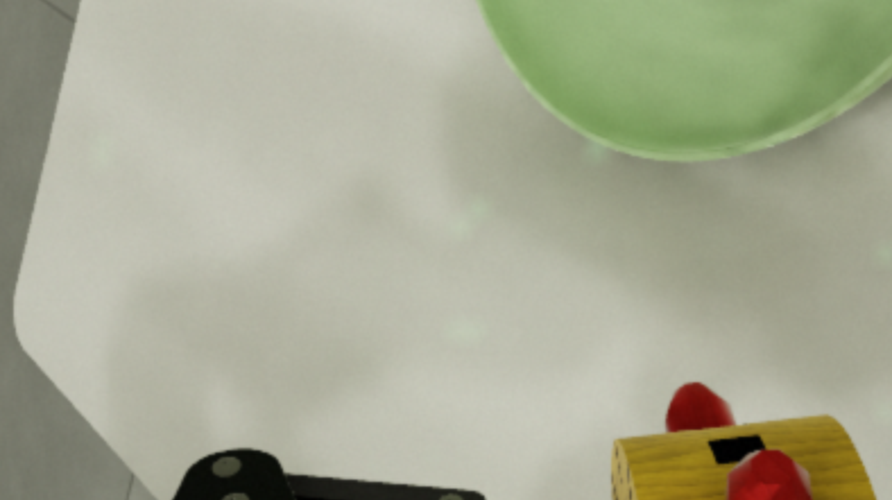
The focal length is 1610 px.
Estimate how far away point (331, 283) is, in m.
0.566
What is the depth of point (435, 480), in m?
0.515
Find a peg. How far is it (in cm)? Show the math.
Location: (779, 496)
Edge pixels: (726, 494), (812, 494)
Apparent span = 812 − 726 = 86 px
Actual span ≈ 1.2 cm
Distance from the camera = focal length × actual span ÷ apparent span = 1610 × 1.2 ÷ 86 = 22.5 cm
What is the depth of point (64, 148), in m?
0.732
